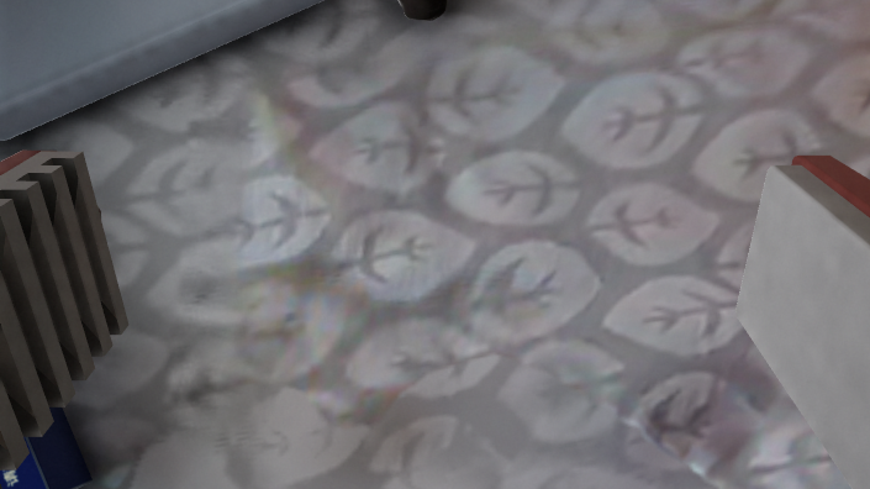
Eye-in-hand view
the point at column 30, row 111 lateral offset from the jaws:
Left: 0.08 metres
